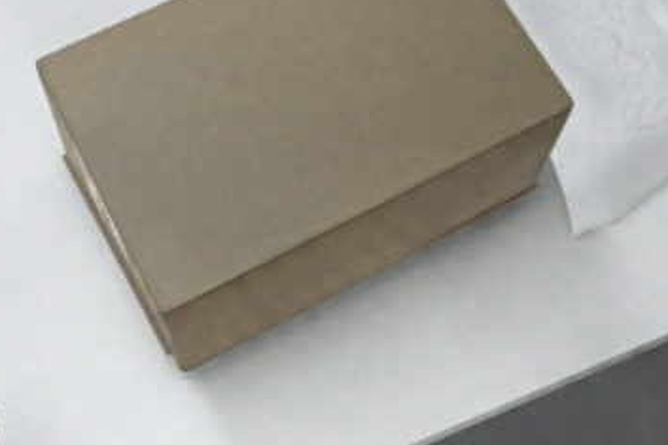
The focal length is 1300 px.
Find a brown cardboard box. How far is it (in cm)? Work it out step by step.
Position in the image: (176, 146)
Edges: (96, 224), (510, 8)
Size in pixels = √((510 − 96)² + (224 − 8)²) = 467 px
Real size ≈ 22.6 cm
Distance from the camera = focal length × real size / size in pixels = 1300 × 22.6 / 467 = 62.9 cm
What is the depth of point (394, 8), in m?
0.632
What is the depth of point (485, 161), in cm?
62.1
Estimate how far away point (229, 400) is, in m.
0.671
